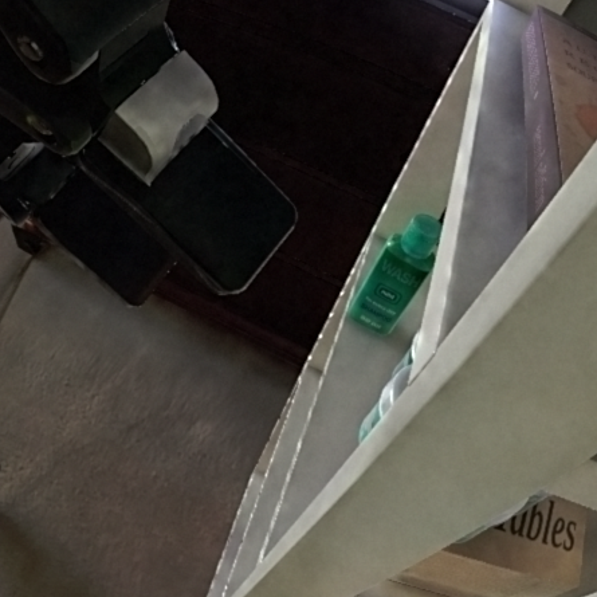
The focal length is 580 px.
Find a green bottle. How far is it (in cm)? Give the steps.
Pixel: (404, 274)
Edges: (377, 259), (422, 285)
Size in pixels = √((422 - 377)² + (285 - 259)²) = 52 px
Real size ≈ 3.5 cm
Distance from the camera = focal length · real size / size in pixels = 580 · 3.5 / 52 = 39.0 cm
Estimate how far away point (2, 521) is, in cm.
81.0
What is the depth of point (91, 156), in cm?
8.2
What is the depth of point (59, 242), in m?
0.132
